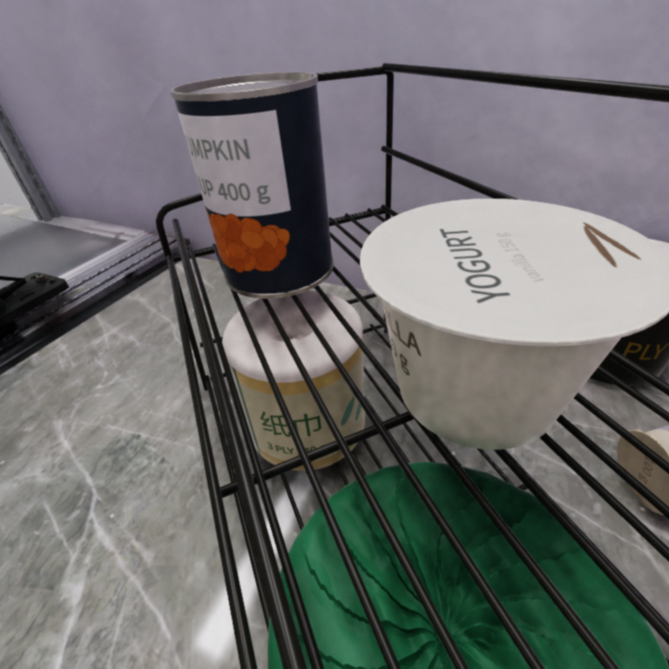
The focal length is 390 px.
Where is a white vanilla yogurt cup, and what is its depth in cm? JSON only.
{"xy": [505, 335], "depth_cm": 9.5}
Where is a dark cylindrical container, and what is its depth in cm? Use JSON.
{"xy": [261, 138], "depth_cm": 18.3}
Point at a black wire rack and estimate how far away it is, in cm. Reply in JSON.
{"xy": [242, 485], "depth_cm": 11.4}
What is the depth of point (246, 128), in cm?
17.9
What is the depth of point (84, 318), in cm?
51.2
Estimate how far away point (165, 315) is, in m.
0.484
